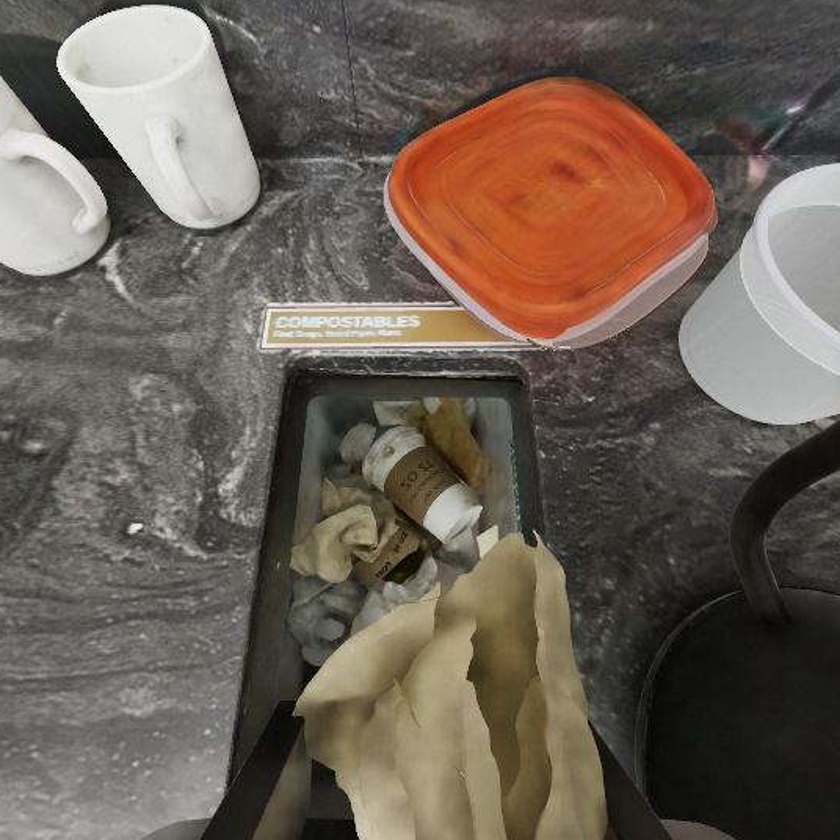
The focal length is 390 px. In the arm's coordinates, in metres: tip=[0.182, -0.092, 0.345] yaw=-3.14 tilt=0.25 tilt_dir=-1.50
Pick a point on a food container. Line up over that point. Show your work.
Food container: pixel (646, 290)
Spot straight below the gripper: (415, 609)
Gap right in the picture ≈ 0.118 m
Gap up in the picture ≈ 0.169 m
Picture right, in the arm's axes = (cos(yaw), sin(yaw)) = (cos(-3.14), sin(-3.14)) = (-1.000, -0.002)
Picture up, in the arm's axes = (-sin(yaw), cos(yaw)) = (0.002, -1.000)
Move = gap right × picture right + gap up × picture up = 0.118 × (-1.000, -0.002) + 0.169 × (0.002, -1.000) = (-0.118, -0.169) m
Goal = tip + move = (0.182, -0.092) + (-0.118, -0.169) = (0.064, -0.261) m
Distance to move = √((-0.118)² + (-0.169)²) = 0.206 m
Lined up before the move (within 0.02 m)? 0.206 ≥ 0.02, so no
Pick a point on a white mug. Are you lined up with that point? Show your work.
White mug: pixel (160, 118)
Spot straight below the gripper: (415, 609)
Gap right in the picture ≈ -0.135 m
Gap up in the picture ≈ 0.257 m
Picture right, in the arm's axes = (cos(yaw), sin(yaw)) = (cos(-3.14), sin(-3.14)) = (-1.000, -0.002)
Picture up, in the arm's axes = (-sin(yaw), cos(yaw)) = (0.002, -1.000)
Move = gap right × picture right + gap up × picture up = -0.135 × (-1.000, -0.002) + 0.257 × (0.002, -1.000) = (0.136, -0.257) m
Goal = tip + move = (0.182, -0.092) + (0.136, -0.257) = (0.318, -0.349) m
Distance to move = √(0.136² + (-0.257)²) = 0.291 m
Lined up (within 0.02 m)? 0.291 ≥ 0.02, so no
